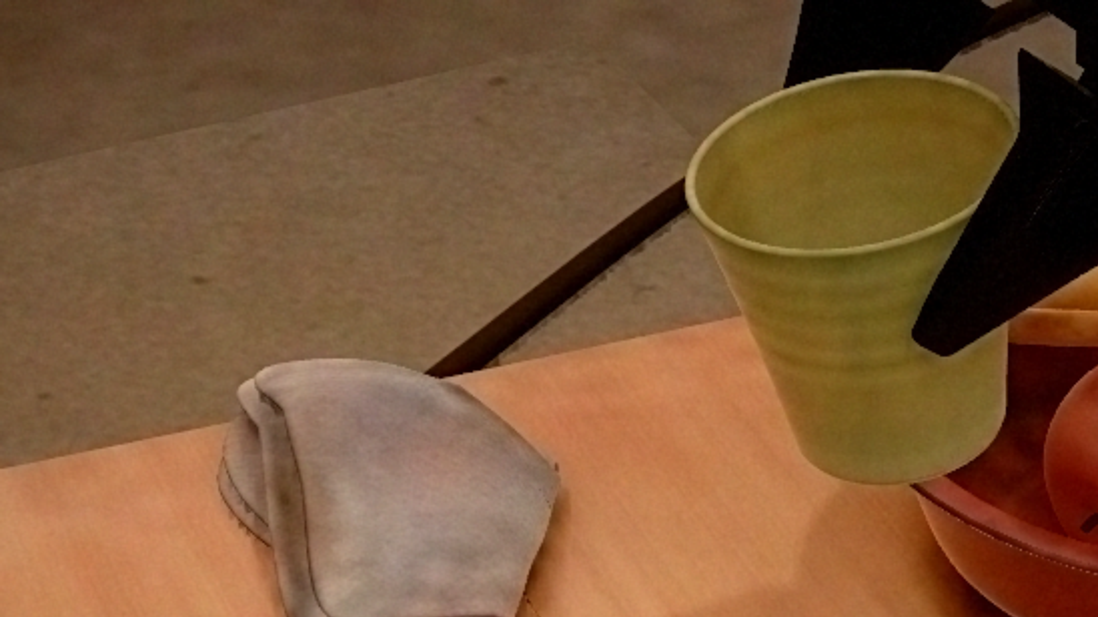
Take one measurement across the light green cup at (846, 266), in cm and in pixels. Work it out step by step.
True size ≈ 9.8 cm
Opposite edges: (836, 478), (856, 72)
Apparent size = √((856 - 836)² + (478 - 72)²) = 406 px
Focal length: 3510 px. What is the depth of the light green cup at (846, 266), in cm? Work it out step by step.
Distance = focal length · true size / apparent size = 3510 · 9.8 / 406 = 84.7 cm
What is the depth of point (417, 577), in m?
0.933
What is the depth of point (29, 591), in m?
0.947
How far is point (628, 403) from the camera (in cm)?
103.0
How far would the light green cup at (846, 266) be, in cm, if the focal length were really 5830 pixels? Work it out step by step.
Distance = focal length · true size / apparent size = 5830 · 9.8 / 406 = 140.7 cm
